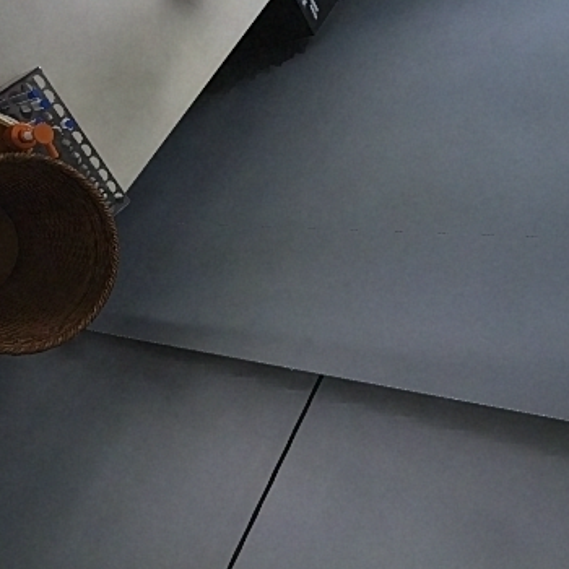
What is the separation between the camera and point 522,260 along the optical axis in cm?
94.1

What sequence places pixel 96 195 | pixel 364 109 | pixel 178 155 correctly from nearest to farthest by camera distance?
pixel 96 195 → pixel 364 109 → pixel 178 155

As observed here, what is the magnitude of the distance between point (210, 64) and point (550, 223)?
2.729 feet

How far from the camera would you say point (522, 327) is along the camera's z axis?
86.4 centimetres

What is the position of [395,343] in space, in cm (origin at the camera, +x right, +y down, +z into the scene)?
(18.7, 9.9, 97.0)

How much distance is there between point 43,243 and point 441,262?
695 mm

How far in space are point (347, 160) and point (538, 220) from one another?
54.5cm

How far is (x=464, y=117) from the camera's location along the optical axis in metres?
1.27

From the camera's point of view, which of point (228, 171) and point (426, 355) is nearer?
point (426, 355)

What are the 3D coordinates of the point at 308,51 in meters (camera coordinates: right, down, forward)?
(0.080, -0.796, 1.957)

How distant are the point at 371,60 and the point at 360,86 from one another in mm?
127

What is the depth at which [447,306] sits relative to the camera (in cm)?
96.2

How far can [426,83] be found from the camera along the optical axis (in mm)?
1437

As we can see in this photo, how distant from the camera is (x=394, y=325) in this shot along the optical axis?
99.6cm

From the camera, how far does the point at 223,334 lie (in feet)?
4.01

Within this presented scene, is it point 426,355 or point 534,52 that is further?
point 534,52

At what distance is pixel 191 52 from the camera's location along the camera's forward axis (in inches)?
50.88

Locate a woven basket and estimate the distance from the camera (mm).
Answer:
(31,260), 1010 mm
